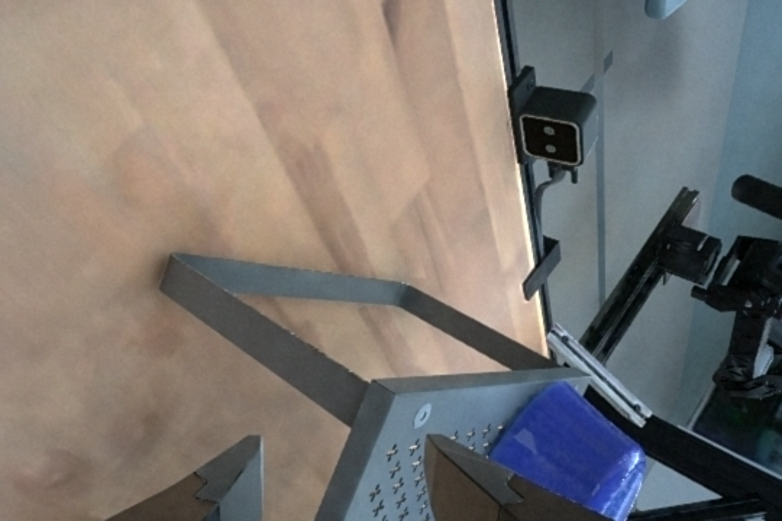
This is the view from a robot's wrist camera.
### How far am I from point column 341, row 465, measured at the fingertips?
Approximately 2.1in

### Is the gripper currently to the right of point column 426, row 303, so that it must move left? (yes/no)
No

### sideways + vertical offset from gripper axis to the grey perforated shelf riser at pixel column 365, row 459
Right 0.3in; down 1.2in

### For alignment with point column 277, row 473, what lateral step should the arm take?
Left 1.3in

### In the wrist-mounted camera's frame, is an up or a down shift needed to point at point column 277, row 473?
Down

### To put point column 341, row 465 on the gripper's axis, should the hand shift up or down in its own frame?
Down

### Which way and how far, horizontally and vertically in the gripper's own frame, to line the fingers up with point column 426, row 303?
Right 2.6in; down 2.8in

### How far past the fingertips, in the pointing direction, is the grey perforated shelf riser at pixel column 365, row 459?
Approximately 1.4in

